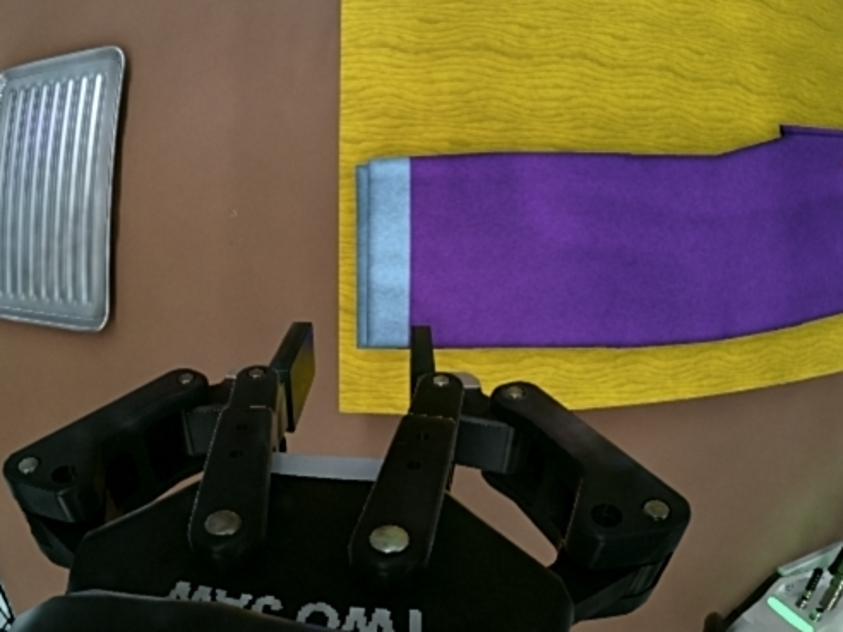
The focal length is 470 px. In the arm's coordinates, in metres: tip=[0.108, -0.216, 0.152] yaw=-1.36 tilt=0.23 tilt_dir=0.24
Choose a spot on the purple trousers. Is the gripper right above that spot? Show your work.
Purple trousers: pixel (465, 216)
Where the gripper would land: (379, 310)
Offset right in the image ≈ 0.048 m
Offset up in the image ≈ 0.054 m
Image right, in the arm's axes = (cos(yaw), sin(yaw)) = (cos(-1.36), sin(-1.36)) = (0.209, -0.978)
Image up, in the arm's axes = (-sin(yaw), cos(yaw)) = (0.978, 0.209)
Move = offset right * image right + offset up * image up = 0.048 * (0.209, -0.978) + 0.054 * (0.978, 0.209) = (0.063, -0.036) m
Target = tip + move = (0.108, -0.216) + (0.063, -0.036) = (0.171, -0.252) m
Distance to move = sqrt(0.063^2 + (-0.036)^2) = 0.073 m
Lined up (within 0.02 m)? 0.073 >= 0.02, so no
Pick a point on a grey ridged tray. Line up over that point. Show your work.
Grey ridged tray: pixel (55, 134)
Where the gripper would land: (379, 310)
Offset right in the image ≈ -0.310 m
Offset up in the image ≈ 0.141 m
Image right, in the arm's axes = (cos(yaw), sin(yaw)) = (cos(-1.36), sin(-1.36)) = (0.209, -0.978)
Image up, in the arm's axes = (-sin(yaw), cos(yaw)) = (0.978, 0.209)
Move = offset right * image right + offset up * image up = -0.310 * (0.209, -0.978) + 0.141 * (0.978, 0.209) = (0.073, 0.333) m
Target = tip + move = (0.108, -0.216) + (0.073, 0.333) = (0.181, 0.117) m
Distance to move = sqrt(0.073^2 + 0.333^2) = 0.341 m
Lined up to begin with (within 0.02 m)? 0.341 >= 0.02, so no
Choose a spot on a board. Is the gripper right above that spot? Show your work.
Board: pixel (720, 28)
Where the gripper would land: (379, 310)
Offset right in the image ≈ 0.252 m
Offset up in the image ≈ 0.198 m
Image right, in the arm's axes = (cos(yaw), sin(yaw)) = (cos(-1.36), sin(-1.36)) = (0.209, -0.978)
Image up, in the arm's axes = (-sin(yaw), cos(yaw)) = (0.978, 0.209)
Move = offset right * image right + offset up * image up = 0.252 * (0.209, -0.978) + 0.198 * (0.978, 0.209) = (0.246, -0.205) m
Target = tip + move = (0.108, -0.216) + (0.246, -0.205) = (0.354, -0.421) m
Distance to move = sqrt(0.246^2 + (-0.205)^2) = 0.320 m
Lined up (within 0.02 m)? 0.320 >= 0.02, so no
